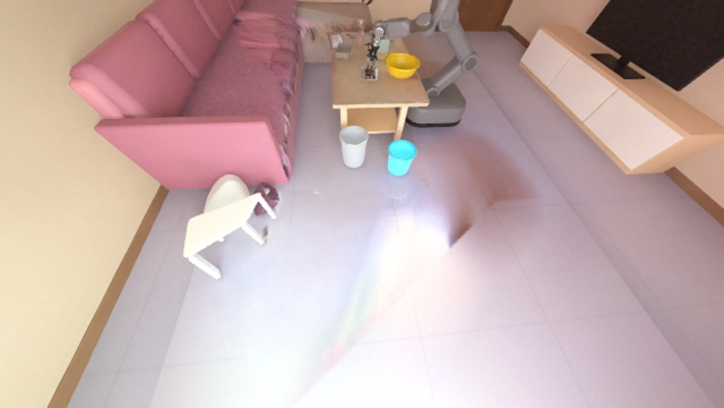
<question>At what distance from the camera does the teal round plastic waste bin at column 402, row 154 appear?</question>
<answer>Around 192 cm.</answer>
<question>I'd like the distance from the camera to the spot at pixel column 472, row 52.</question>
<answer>Around 183 cm.</answer>
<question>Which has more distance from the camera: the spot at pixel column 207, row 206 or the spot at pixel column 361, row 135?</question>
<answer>The spot at pixel column 361, row 135.</answer>
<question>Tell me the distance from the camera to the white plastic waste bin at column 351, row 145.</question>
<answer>Around 167 cm.</answer>
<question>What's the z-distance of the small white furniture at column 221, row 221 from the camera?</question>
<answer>Around 124 cm.</answer>
